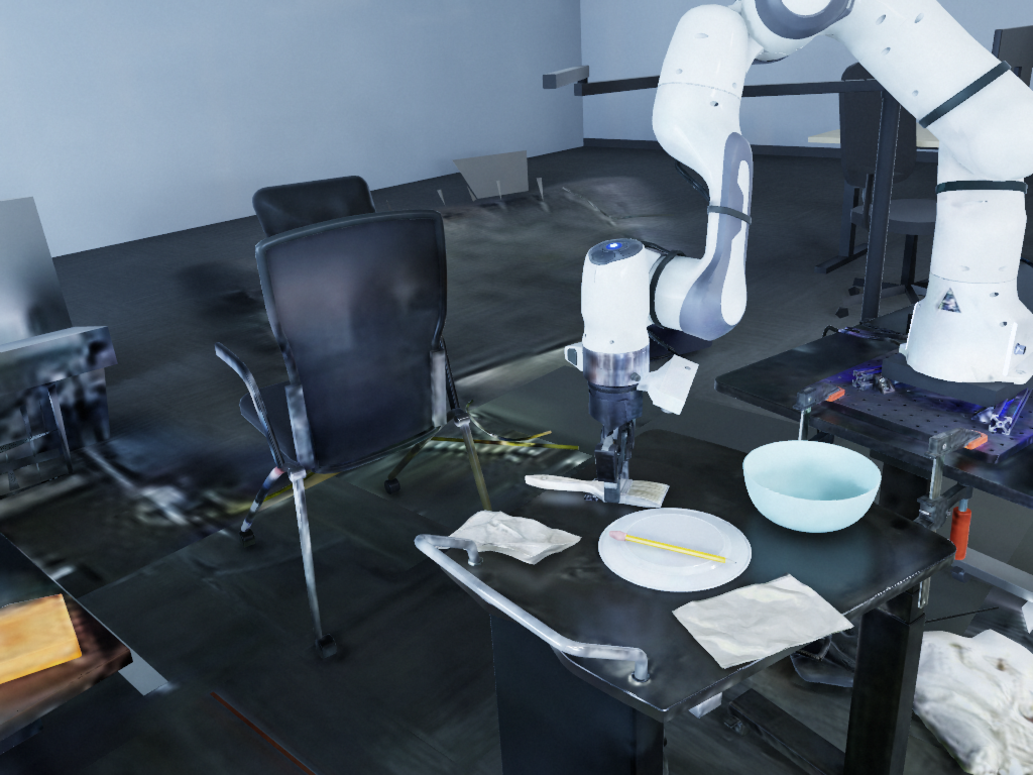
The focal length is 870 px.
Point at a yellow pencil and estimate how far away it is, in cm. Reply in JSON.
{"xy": [616, 536], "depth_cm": 110.0}
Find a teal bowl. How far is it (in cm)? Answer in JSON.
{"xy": [798, 492], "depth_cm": 120.7}
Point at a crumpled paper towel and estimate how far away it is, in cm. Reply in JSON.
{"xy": [800, 615], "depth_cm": 96.2}
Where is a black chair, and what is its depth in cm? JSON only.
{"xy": [392, 374], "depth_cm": 206.7}
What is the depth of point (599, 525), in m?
1.17
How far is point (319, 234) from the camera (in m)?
1.82
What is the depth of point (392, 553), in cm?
241.6
